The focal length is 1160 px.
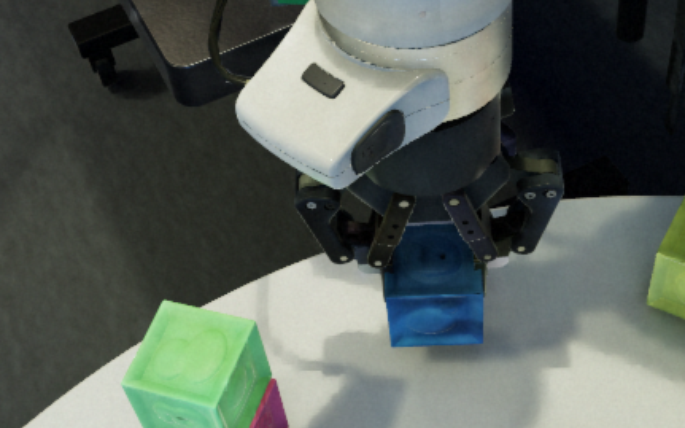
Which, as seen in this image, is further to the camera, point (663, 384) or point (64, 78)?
point (64, 78)

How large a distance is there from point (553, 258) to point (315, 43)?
29.9 cm

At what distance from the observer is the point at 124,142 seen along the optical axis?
188.0cm

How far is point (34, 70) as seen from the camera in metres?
2.012

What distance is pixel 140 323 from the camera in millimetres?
1648

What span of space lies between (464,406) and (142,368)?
0.197m

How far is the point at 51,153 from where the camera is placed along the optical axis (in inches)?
74.04

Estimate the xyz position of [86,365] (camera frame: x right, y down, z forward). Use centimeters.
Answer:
(-35.6, 21.0, 161.3)

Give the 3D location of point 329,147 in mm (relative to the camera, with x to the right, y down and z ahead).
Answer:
(-5, -27, 475)

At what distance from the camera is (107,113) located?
1.926m

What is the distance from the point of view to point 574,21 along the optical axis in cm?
195.5

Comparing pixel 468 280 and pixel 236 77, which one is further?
pixel 468 280

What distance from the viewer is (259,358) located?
2.043 feet

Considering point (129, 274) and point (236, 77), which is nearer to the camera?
point (236, 77)

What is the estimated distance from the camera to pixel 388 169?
0.547m

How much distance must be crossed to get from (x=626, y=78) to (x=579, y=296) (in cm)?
121.0

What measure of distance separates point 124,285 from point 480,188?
117.7cm

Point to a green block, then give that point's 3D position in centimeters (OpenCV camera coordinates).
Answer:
(180, 392), at (-8.1, 8.9, 58.1)
